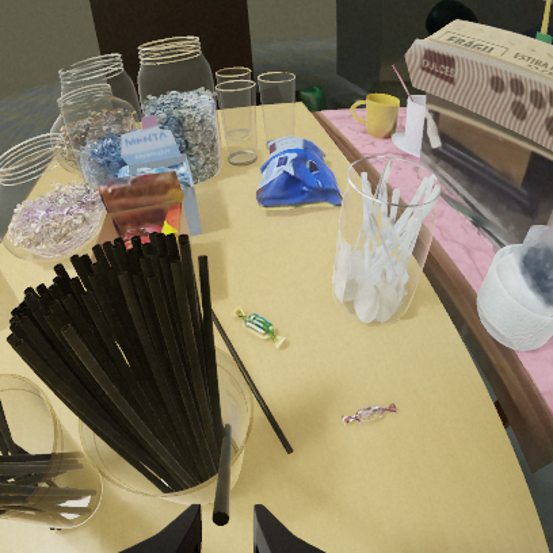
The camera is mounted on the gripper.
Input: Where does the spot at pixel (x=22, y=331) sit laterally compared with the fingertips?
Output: Close to 4.2 inches to the left.
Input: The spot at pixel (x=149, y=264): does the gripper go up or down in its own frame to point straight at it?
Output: Move the gripper up.
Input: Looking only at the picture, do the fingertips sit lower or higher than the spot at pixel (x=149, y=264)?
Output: In the picture, the fingertips appear lower than the spot at pixel (x=149, y=264).
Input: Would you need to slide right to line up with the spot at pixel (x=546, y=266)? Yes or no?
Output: Yes.
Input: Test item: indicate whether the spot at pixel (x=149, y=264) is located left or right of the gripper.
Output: Going by the photo, left.
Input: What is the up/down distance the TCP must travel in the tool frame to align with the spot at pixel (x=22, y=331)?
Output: Just 2.0 inches up.
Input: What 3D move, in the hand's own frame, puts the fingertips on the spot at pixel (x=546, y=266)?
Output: Move 13.6 inches to the right, 3.2 inches up and 8.0 inches forward.
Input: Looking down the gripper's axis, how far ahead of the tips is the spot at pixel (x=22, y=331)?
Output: Roughly 2.5 inches.
